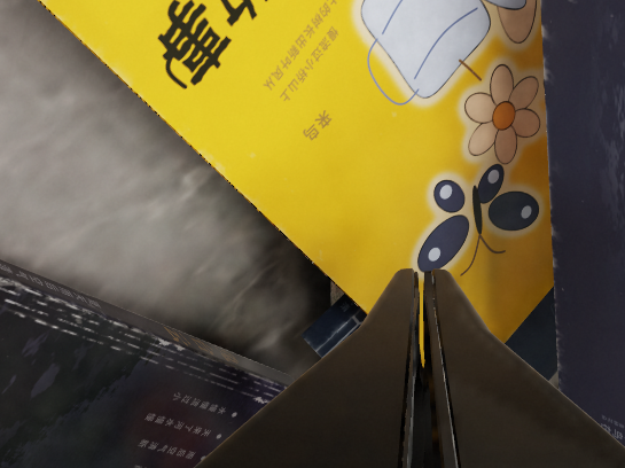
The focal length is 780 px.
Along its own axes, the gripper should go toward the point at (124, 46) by 2.4 in left and 1.4 in up.
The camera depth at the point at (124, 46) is 6.2 in.
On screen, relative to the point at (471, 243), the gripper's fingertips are lower.
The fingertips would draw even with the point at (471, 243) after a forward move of 3.1 in.
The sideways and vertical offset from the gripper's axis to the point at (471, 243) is 0.6 in right and 1.6 in down.
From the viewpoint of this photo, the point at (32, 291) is 7.1 in away.
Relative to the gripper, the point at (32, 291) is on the left.
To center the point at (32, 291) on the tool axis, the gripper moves 3.6 in left and 0.9 in down.
